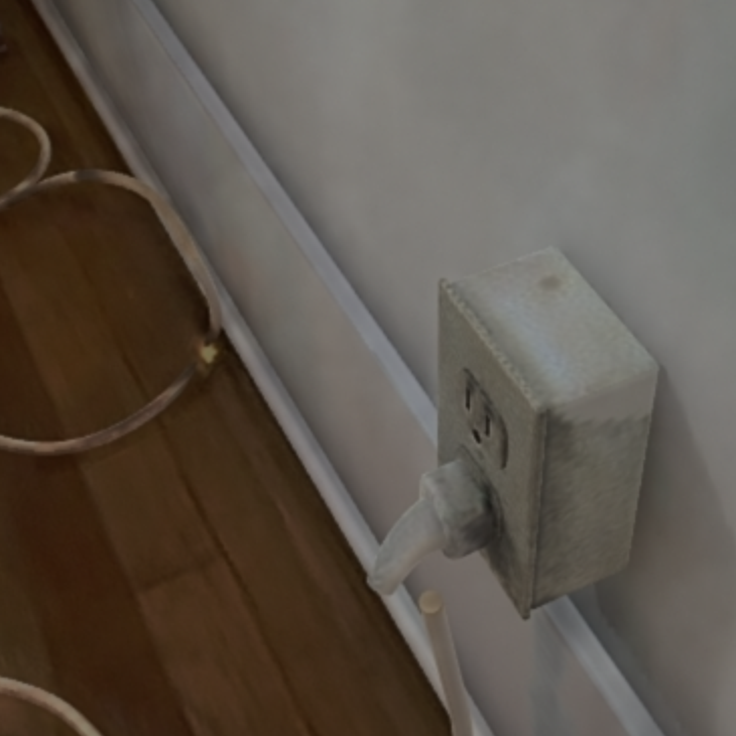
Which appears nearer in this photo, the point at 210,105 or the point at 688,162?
the point at 688,162

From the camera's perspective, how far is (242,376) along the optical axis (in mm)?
883

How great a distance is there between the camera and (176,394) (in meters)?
0.869

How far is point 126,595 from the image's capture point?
775mm

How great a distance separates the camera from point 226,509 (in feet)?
2.666

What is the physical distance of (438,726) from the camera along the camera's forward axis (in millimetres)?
715

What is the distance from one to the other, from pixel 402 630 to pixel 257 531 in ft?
0.362

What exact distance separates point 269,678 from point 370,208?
0.260 m

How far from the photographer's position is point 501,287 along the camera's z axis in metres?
0.448

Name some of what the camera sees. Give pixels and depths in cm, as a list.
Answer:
- plug [458,503]: 46.7 cm
- wall socket [511,353]: 42.7 cm

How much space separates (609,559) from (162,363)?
1.518ft

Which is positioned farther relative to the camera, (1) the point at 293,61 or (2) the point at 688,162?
(1) the point at 293,61

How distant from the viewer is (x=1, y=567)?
0.790 meters

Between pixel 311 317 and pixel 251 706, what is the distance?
199mm

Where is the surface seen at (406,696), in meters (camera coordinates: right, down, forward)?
(0.020, 0.166, 0.727)

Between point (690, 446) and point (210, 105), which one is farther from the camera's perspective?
point (210, 105)

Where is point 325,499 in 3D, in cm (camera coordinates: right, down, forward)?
(-2.4, 7.3, 79.9)

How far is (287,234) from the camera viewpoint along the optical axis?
72.6cm
